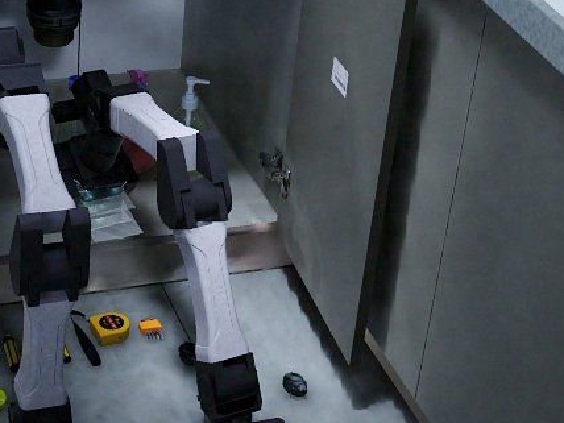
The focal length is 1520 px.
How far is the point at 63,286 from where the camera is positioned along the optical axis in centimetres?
193.1

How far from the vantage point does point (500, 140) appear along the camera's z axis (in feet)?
6.253

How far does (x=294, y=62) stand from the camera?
2.430 meters

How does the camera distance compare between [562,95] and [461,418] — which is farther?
[461,418]

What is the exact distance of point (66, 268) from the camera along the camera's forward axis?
191.9 centimetres

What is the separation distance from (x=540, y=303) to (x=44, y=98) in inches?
26.94

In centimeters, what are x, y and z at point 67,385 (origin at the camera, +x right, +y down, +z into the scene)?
(-32.9, 26.7, 233.4)

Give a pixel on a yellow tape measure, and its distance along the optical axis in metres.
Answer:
(113, 323), 2.437 metres

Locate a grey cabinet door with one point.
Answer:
(340, 82)

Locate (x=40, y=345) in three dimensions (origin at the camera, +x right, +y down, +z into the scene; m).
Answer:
(-0.317, 0.176, 1.988)

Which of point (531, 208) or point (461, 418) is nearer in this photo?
point (531, 208)

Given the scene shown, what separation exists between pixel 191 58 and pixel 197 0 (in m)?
0.125

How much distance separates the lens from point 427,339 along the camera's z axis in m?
2.169

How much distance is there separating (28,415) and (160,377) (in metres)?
0.351

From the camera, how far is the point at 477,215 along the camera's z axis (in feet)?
6.511

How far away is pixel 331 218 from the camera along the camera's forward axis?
2.307 metres

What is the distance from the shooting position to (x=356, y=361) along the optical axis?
228.8 cm

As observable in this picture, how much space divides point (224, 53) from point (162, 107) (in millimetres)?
192

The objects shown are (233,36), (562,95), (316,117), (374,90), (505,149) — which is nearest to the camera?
(562,95)
